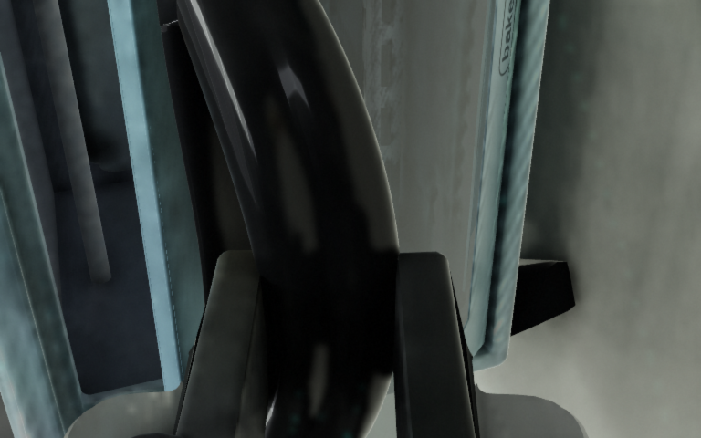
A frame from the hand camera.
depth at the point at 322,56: 9.8 centimetres
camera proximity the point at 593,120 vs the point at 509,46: the point at 509,46
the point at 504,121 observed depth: 24.9 centimetres
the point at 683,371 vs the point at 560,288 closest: the point at 683,371
